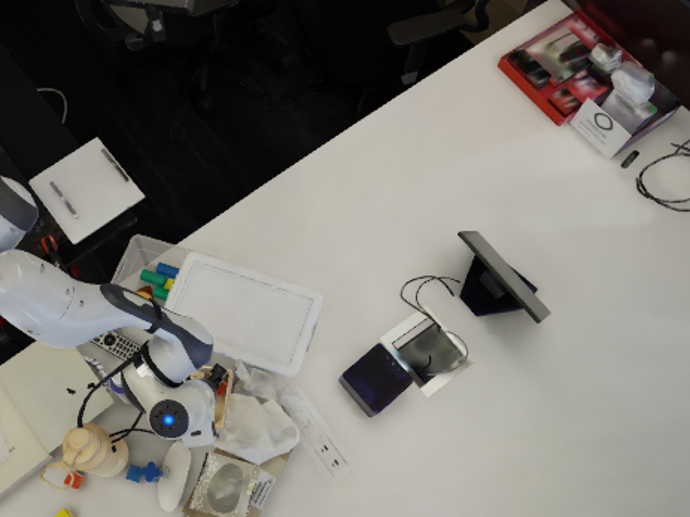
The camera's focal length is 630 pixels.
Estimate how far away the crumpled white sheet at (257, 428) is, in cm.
138.4
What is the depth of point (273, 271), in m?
1.573
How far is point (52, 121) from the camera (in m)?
1.588
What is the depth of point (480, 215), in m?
1.605
